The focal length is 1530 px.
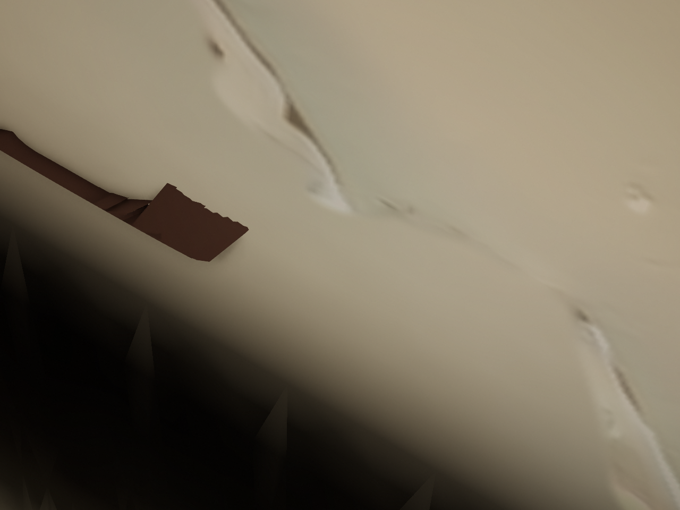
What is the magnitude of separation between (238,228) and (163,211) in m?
0.024

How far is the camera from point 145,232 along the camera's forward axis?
0.422m

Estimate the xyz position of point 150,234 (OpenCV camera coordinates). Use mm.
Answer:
(-52, -6, 421)

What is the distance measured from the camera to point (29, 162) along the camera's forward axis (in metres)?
0.431

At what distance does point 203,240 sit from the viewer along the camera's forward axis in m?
0.411

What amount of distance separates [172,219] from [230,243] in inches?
0.73

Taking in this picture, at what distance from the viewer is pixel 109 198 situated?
424 millimetres

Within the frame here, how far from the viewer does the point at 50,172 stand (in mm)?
430

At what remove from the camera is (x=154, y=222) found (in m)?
0.417

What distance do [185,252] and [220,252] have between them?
1.3 cm

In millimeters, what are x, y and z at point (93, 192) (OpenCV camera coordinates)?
(-69, -18, 426)

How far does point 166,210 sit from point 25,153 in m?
0.049

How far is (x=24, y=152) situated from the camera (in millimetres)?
431

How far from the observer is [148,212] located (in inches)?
16.37

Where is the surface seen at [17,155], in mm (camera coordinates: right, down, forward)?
(-91, -28, 432)

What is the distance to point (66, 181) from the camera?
1.405 ft
